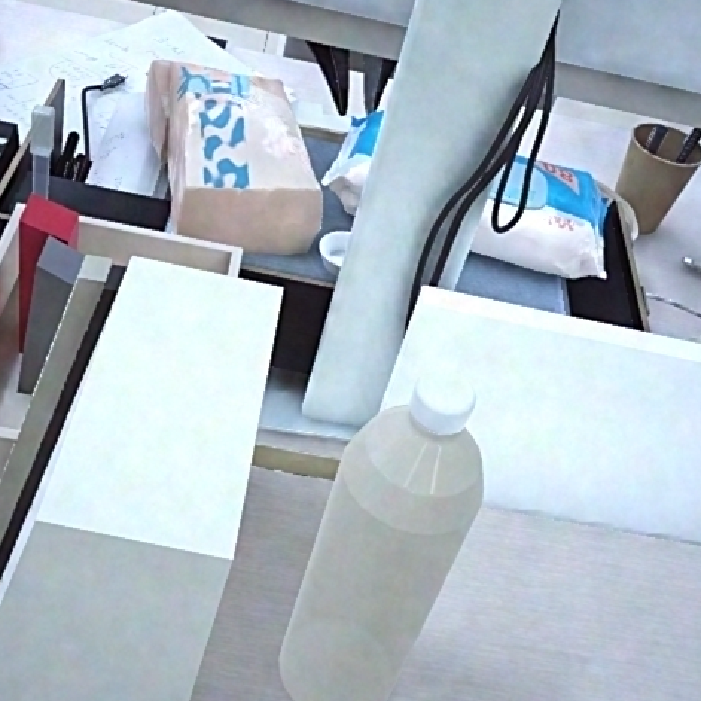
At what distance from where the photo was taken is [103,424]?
0.327m

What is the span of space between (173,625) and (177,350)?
0.285ft

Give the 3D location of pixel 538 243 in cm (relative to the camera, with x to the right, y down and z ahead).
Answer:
(13.5, -7.7, 80.4)

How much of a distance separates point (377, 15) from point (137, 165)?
23.9 cm

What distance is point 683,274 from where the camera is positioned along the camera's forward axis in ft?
3.598

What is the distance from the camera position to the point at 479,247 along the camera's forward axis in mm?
819

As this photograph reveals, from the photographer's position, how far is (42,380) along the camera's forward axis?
42.8 centimetres

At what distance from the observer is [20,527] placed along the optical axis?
0.490 m

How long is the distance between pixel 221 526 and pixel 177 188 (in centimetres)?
49.6

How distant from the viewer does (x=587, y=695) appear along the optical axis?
71.5 centimetres

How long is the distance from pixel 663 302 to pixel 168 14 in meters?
0.619

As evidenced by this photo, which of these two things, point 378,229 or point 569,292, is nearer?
point 378,229

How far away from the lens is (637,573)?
800mm

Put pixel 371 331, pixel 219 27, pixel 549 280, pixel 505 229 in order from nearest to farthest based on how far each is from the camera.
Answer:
pixel 505 229, pixel 371 331, pixel 549 280, pixel 219 27

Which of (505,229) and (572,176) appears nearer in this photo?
(505,229)

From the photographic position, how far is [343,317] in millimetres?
762

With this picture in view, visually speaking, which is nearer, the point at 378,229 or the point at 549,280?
the point at 378,229

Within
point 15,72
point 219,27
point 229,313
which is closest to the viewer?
point 229,313

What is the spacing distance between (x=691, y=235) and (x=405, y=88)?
0.601m

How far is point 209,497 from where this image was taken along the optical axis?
1.036 ft

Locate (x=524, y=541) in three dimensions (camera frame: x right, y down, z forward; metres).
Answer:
(0.124, 0.136, 0.798)

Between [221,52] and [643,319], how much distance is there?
0.599 m

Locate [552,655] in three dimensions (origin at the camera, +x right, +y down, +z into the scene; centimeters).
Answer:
(13.1, 19.8, 73.1)
